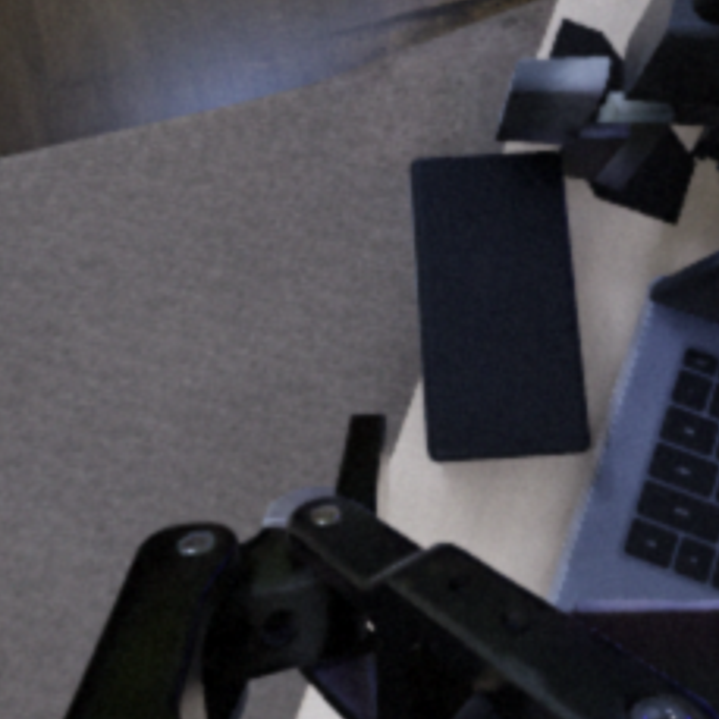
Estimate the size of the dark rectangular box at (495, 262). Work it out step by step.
Physical size ≈ 14.2 cm
Opposite edges: (488, 154), (508, 458)
Size in pixels = √((508 − 488)² + (458 − 154)²) = 305 px
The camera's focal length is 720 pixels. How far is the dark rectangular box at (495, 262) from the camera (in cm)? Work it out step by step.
Distance from the camera = focal length × physical size ÷ size in pixels = 720 × 14.2 ÷ 305 = 33.5 cm
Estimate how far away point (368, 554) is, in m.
0.10
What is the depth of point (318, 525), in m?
0.11
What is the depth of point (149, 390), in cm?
109.6
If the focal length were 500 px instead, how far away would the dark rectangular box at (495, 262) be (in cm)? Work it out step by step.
Distance from the camera = focal length × physical size ÷ size in pixels = 500 × 14.2 ÷ 305 = 23.3 cm
